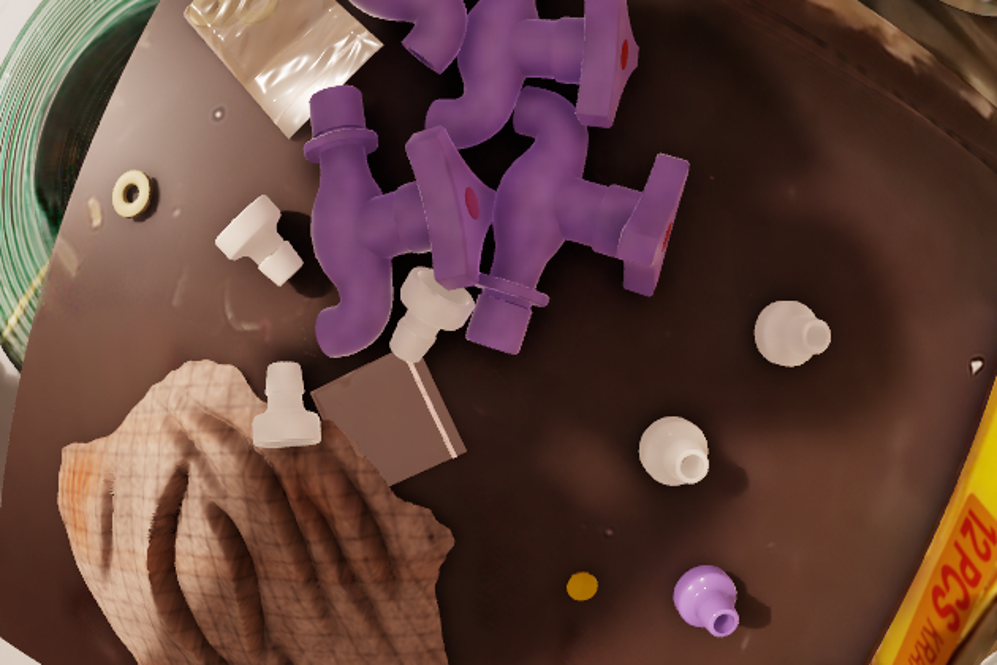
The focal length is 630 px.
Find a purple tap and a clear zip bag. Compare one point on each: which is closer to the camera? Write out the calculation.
Purple tap: at (450, 230), depth ~ 17.7 cm
Clear zip bag: at (382, 414), depth ~ 22.3 cm
Depths: 17.7 < 22.3
Closer to the camera: purple tap
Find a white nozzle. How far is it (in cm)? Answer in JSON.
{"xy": [277, 418], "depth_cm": 19.8}
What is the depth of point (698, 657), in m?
0.252
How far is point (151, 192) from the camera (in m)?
0.200
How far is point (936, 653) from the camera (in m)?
0.207
